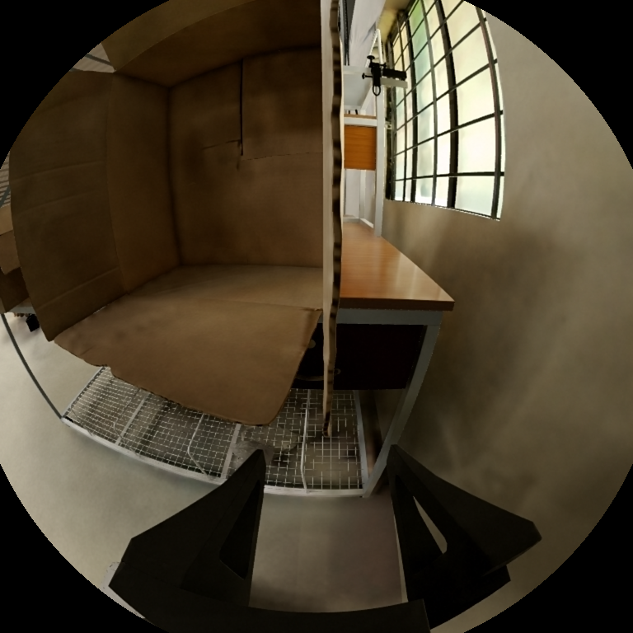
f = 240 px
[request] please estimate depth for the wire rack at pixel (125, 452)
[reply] That's 0.749 m.
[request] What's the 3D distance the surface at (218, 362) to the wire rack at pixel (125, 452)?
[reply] Around 1.149 m.
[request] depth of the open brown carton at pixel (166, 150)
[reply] It's about 0.358 m away.
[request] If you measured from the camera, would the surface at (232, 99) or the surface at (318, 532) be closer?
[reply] The closer one is the surface at (232, 99).
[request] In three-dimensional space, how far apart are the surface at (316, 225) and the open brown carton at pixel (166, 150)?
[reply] roughly 0.380 m
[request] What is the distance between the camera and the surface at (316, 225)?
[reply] That's 0.403 m.
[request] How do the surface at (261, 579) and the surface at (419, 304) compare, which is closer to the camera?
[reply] The surface at (419, 304), by the look of it.
